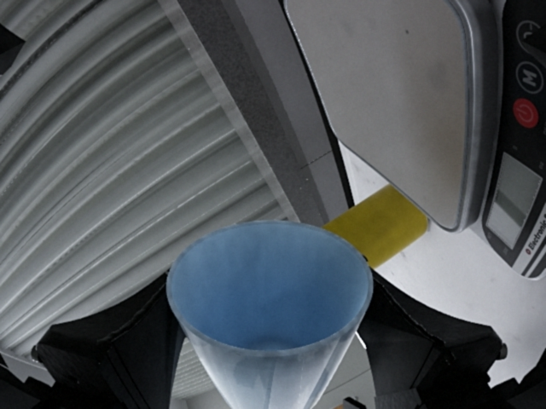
1. At what distance from the camera does the light blue cup seen at 258,329 appear?
~15.2 centimeters
2. I need to know if pixel 383,318 is closer than 20 centimeters to the camera. Answer yes or no.
yes
3. Measure how far pixel 354,243 and the light blue cup seen at 258,329 are from each other.
~11.5 centimeters
4. What's the depth to pixel 52,10?
~49.2 centimeters
5. Estimate the distance that separates pixel 478,149 and pixel 383,318.
~7.5 centimeters
6. Could you tell me how far apart pixel 131,2 and pixel 66,176 really are?
~65.9 centimeters
7. What distance is there between pixel 52,10 and pixel 8,161?
~53.9 centimeters
8. For this image, determine the depth of pixel 8,161.
~66.3 centimeters
